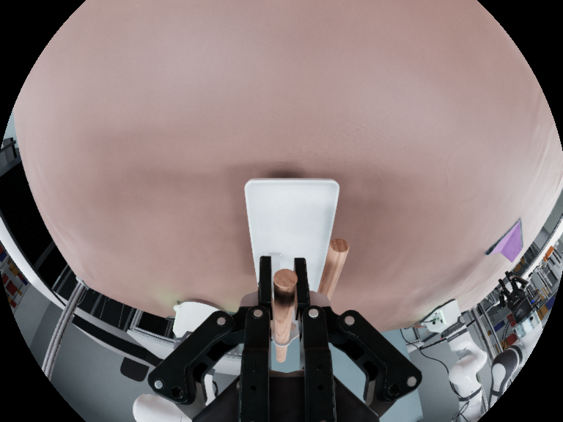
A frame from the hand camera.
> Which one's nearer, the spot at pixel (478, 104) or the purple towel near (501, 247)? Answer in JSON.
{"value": "spot at pixel (478, 104)"}
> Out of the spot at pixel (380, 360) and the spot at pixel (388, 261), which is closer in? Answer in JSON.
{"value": "spot at pixel (380, 360)"}
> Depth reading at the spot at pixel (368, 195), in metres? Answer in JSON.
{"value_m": 0.298}
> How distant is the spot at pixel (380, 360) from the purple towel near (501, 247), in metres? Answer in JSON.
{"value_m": 0.871}
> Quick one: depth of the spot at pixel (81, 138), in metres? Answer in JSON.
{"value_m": 0.213}
